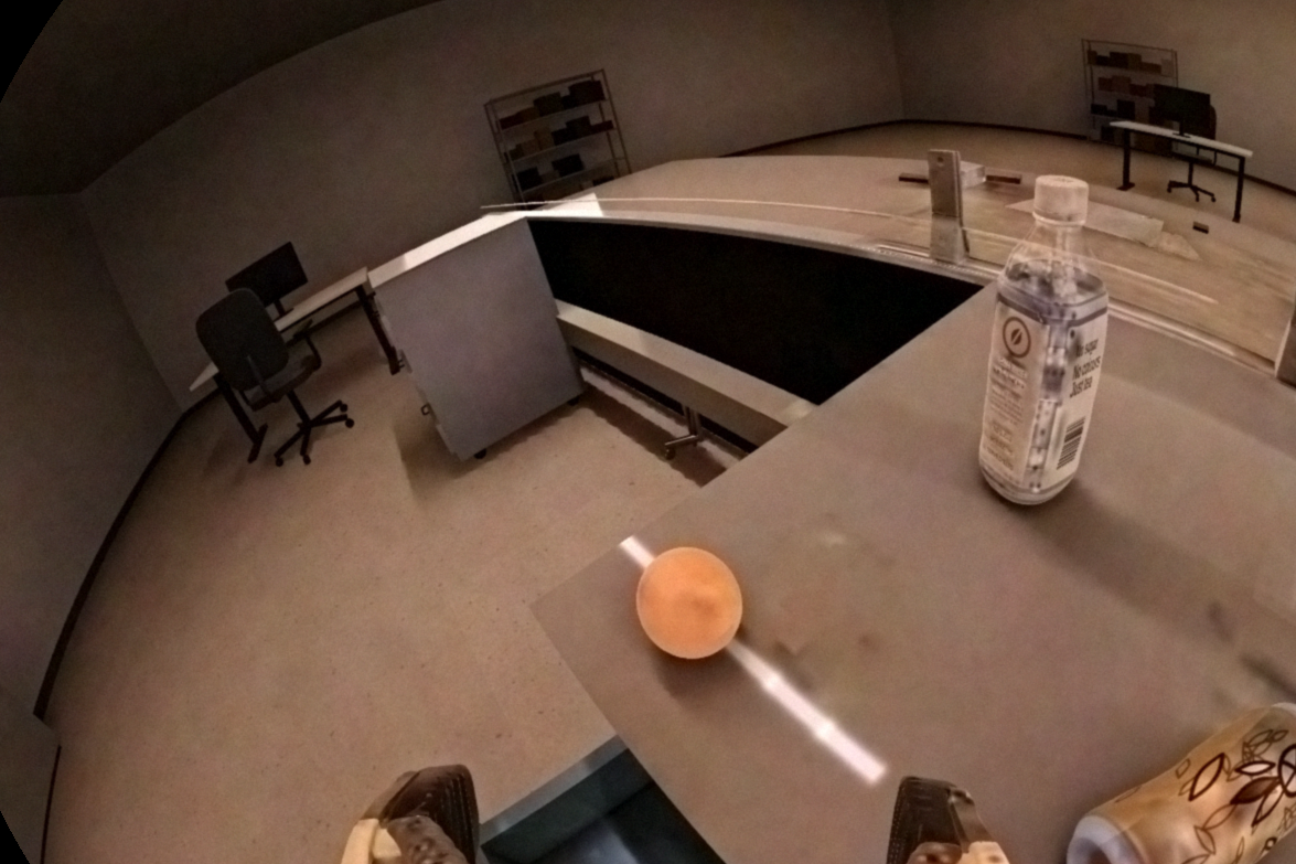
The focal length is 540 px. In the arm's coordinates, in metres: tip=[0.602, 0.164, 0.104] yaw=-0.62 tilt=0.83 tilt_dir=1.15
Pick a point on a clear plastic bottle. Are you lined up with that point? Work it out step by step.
Clear plastic bottle: at (1036, 354)
Going straight down, the gripper lands at: (742, 861)
Error right in the image ~ 0.185 m
Error up in the image ~ 0.180 m
Image right, in the arm's axes = (cos(yaw), sin(yaw)) = (cos(-0.62), sin(-0.62)) = (0.814, -0.581)
Image up, in the arm's axes = (-sin(yaw), cos(yaw)) = (0.581, 0.814)
Move = error right * image right + error up * image up = 0.185 * (0.814, -0.581) + 0.180 * (0.581, 0.814) = (0.255, 0.039) m
New position = tip + move = (0.602, 0.164) + (0.255, 0.039) = (0.857, 0.203) m
Distance to move = sqrt(0.255**2 + 0.039**2) = 0.258 m
Lined up (within 0.02 m)? 0.258 >= 0.02, so no
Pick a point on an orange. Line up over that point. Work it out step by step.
Orange: at (685, 579)
Going straight down, the gripper lands at: (742, 861)
Error right in the image ~ -0.013 m
Error up in the image ~ 0.122 m
Image right, in the arm's axes = (cos(yaw), sin(yaw)) = (cos(-0.62), sin(-0.62)) = (0.814, -0.581)
Image up, in the arm's axes = (-sin(yaw), cos(yaw)) = (0.581, 0.814)
Move = error right * image right + error up * image up = -0.013 * (0.814, -0.581) + 0.122 * (0.581, 0.814) = (0.060, 0.107) m
New position = tip + move = (0.602, 0.164) + (0.060, 0.107) = (0.662, 0.271) m
Distance to move = sqrt(0.060**2 + 0.107**2) = 0.123 m
Lined up before the move (within 0.02 m)? 0.123 >= 0.02, so no
